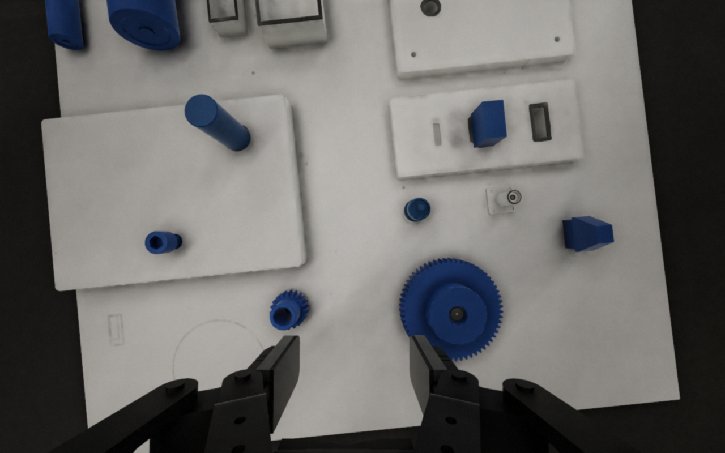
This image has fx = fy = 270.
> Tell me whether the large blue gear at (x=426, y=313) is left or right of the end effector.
right
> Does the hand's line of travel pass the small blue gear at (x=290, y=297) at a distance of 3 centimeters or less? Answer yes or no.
No
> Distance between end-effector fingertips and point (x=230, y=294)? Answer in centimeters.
9.6
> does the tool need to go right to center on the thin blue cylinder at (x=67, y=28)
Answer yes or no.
No
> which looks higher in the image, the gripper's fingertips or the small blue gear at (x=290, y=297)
The small blue gear at (x=290, y=297)
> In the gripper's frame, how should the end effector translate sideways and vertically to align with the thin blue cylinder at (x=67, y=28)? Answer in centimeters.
left by 17.9, up by 18.8
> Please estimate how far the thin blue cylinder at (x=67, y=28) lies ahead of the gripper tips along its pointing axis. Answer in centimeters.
3.0
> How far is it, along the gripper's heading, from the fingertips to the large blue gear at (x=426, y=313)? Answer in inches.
1.2
